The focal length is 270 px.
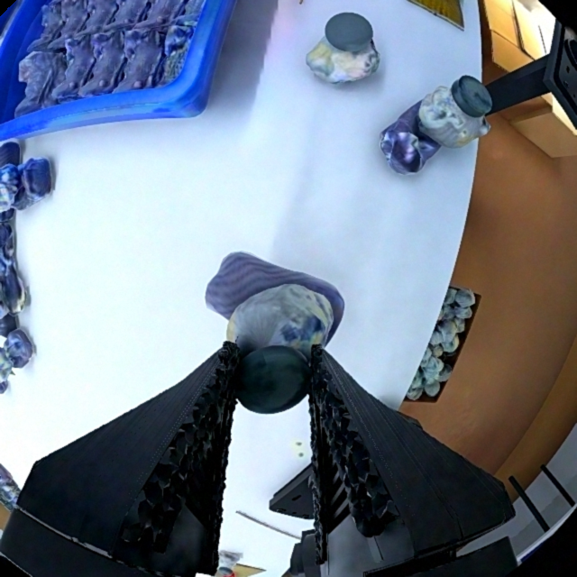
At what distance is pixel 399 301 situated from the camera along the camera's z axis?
211 millimetres

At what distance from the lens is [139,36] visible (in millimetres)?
115

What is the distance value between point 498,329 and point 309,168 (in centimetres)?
139.9

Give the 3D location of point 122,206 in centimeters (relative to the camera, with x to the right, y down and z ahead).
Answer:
(-13.4, -6.6, 18.6)

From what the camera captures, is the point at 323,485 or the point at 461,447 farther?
the point at 461,447

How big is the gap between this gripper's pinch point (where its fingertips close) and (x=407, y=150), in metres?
0.151

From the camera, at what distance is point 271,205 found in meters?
0.190

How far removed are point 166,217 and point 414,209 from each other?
191 mm

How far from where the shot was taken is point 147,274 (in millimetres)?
201

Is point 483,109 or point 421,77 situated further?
point 421,77

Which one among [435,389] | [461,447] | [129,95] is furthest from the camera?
[461,447]

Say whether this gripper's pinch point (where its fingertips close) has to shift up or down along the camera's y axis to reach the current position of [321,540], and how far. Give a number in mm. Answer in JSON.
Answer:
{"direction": "down", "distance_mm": 45}

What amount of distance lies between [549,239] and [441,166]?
149.0 cm

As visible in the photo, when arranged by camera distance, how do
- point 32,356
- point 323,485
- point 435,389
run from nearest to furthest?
1. point 323,485
2. point 32,356
3. point 435,389

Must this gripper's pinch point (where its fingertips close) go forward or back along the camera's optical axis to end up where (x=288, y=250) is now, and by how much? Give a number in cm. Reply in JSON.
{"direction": "forward", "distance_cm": 10.1}

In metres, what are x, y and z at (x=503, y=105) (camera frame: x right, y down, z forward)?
(0.385, -0.327, 0.302)

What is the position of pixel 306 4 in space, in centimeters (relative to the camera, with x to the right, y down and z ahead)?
(1.5, -24.1, 14.2)

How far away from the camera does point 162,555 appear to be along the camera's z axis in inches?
1.02

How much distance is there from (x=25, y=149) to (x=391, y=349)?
417 mm

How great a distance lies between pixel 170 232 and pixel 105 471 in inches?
7.52

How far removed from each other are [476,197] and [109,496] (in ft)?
4.190

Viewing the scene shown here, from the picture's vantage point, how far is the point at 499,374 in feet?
3.788

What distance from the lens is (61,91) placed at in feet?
0.412

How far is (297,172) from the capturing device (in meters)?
0.184

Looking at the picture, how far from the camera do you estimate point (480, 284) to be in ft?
3.333

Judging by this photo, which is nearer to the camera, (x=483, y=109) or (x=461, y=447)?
(x=483, y=109)

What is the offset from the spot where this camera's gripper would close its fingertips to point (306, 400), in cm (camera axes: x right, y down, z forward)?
(2.2, 7.6, 13.6)
